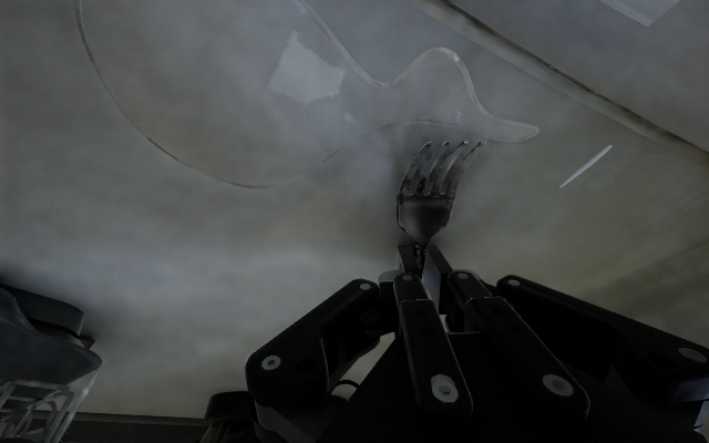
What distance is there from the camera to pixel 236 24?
0.084 meters

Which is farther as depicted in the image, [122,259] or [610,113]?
[122,259]

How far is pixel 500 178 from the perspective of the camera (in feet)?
0.420

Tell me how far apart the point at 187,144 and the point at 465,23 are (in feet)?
0.351

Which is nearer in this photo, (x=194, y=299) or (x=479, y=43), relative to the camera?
(x=479, y=43)

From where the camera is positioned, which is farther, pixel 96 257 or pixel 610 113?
pixel 96 257

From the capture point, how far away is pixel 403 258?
144mm

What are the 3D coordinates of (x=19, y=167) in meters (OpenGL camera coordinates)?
(-0.143, 0.023, -0.122)

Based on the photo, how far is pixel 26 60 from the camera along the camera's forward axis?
9.1cm

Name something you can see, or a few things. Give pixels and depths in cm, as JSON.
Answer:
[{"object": "fork", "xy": [410, 210], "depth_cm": 13.8}, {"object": "dish rack", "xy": [55, 353], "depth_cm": 23.7}]

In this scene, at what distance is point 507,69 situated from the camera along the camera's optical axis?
9.4cm

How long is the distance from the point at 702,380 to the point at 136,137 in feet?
0.623

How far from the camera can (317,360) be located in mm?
79

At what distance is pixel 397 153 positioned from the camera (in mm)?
118

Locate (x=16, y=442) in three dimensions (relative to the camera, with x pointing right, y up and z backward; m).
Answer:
(-0.192, -0.125, -0.162)

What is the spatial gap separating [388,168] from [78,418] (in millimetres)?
822

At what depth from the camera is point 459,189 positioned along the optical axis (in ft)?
0.436

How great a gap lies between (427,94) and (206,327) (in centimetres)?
25.7
